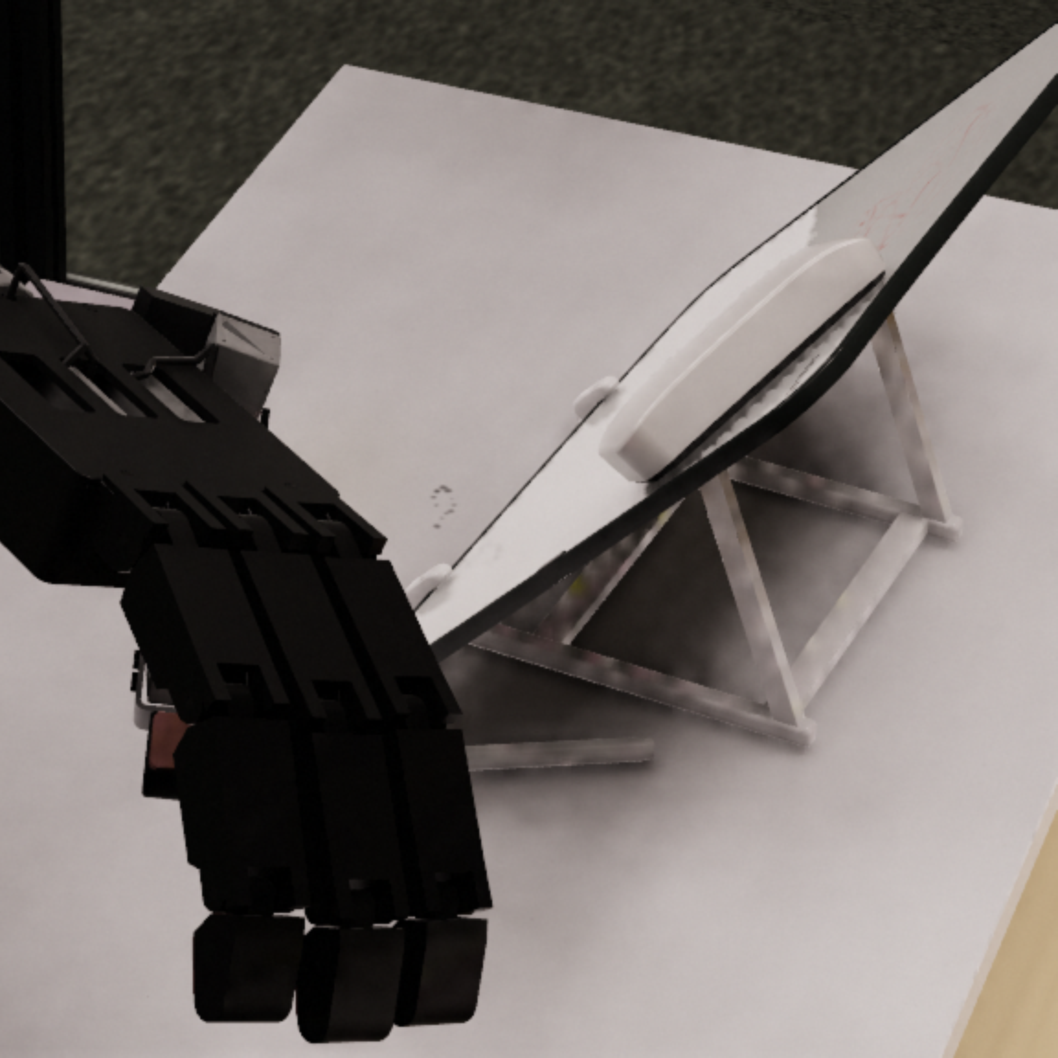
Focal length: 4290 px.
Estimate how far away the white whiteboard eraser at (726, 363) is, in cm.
158.8
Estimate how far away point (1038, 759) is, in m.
1.756
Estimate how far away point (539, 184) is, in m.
2.138
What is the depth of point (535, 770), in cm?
174.4
